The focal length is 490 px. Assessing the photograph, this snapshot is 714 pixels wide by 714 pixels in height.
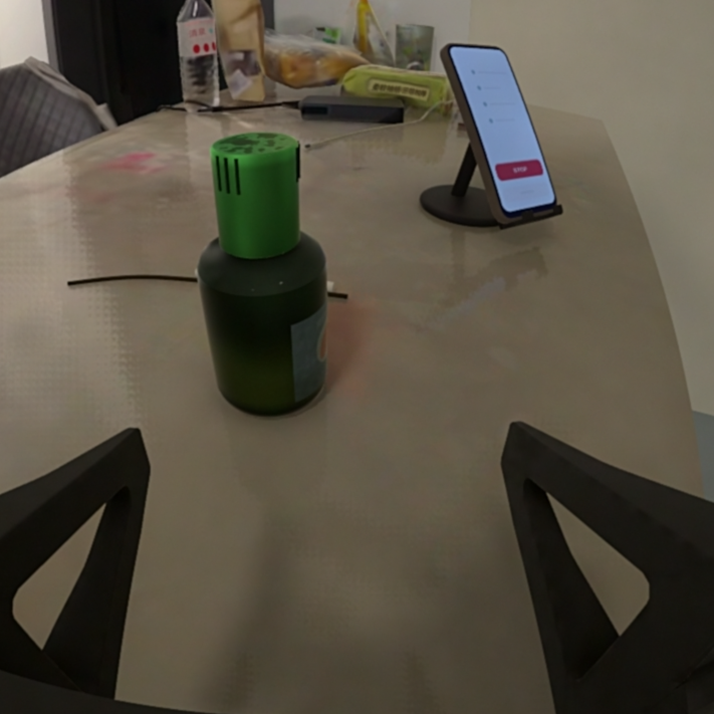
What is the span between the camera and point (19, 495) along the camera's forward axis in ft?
0.218

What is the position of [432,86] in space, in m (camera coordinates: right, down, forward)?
(0.126, -0.435, 0.708)

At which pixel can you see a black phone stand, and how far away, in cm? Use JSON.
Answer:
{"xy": [476, 213], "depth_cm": 44.0}

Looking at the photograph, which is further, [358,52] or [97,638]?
[358,52]

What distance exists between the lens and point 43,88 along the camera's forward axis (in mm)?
935

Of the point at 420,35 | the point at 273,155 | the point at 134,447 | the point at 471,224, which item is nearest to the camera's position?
the point at 134,447

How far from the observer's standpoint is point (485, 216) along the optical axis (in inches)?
17.17

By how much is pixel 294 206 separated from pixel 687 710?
7.94 inches

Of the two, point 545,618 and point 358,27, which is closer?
point 545,618

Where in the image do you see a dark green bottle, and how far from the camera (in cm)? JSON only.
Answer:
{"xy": [283, 295], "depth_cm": 20.1}

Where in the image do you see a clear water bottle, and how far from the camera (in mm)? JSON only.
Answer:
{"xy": [196, 28], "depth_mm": 665}

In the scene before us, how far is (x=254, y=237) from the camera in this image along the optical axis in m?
0.193

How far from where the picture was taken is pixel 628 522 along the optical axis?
0.068 metres

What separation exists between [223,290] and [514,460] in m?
0.137

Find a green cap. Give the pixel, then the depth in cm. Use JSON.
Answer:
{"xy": [245, 175], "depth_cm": 17.5}

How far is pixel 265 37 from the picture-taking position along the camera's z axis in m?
0.904

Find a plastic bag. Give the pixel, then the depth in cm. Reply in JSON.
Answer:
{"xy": [326, 59], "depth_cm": 81.2}

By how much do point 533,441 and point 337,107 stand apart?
0.723m

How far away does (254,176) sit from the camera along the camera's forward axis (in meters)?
0.175

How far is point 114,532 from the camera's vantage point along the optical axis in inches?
3.75

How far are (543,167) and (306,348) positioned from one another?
0.312 metres

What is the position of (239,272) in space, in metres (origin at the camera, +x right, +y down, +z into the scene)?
(-0.049, -0.035, 0.198)

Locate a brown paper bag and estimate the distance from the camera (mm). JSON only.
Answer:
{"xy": [239, 70], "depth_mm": 765}
